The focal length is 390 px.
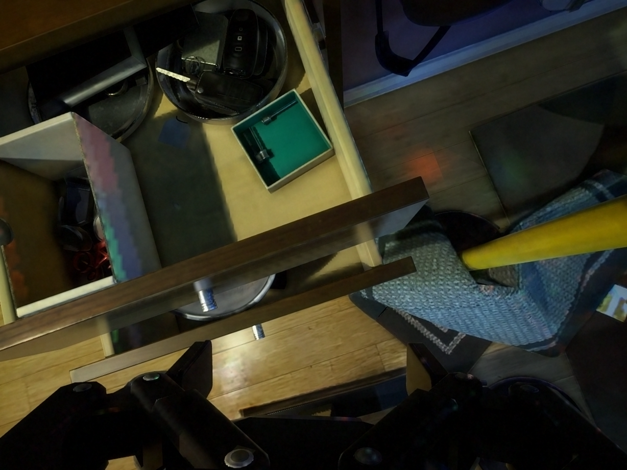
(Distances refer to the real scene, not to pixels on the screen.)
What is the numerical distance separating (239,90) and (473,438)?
33.5 centimetres

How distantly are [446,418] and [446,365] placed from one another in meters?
1.268

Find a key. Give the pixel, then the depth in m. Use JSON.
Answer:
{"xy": [239, 96], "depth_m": 0.362}

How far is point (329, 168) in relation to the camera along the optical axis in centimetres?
37.0

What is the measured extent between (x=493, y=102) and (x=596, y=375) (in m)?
0.941

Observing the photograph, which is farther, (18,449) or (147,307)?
(147,307)

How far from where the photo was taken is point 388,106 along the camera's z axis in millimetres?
1397

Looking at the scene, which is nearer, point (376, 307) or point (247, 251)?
point (247, 251)

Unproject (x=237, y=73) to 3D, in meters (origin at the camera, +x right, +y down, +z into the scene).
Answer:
(-0.072, -0.154, 0.371)

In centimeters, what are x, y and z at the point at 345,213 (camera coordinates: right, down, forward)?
(2.0, -1.4, 24.8)

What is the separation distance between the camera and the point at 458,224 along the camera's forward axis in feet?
4.176

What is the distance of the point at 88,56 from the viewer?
37.5 cm

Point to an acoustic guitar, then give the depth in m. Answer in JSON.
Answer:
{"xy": [476, 10], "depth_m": 0.803}

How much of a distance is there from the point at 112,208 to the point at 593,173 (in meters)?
1.466

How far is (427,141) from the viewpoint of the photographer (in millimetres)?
1365

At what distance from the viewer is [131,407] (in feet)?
0.383

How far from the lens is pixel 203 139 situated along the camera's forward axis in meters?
0.386

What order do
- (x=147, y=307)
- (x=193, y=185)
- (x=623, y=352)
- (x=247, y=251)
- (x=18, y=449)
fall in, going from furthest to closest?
(x=623, y=352), (x=193, y=185), (x=147, y=307), (x=247, y=251), (x=18, y=449)

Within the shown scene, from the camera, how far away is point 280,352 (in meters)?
1.315
